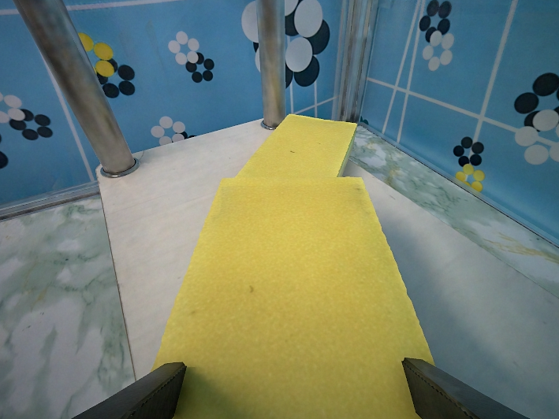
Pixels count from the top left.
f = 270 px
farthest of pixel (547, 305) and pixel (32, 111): pixel (32, 111)
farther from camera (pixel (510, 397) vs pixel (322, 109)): pixel (322, 109)
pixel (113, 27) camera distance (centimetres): 30.9
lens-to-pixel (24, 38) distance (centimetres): 28.7
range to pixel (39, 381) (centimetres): 18.4
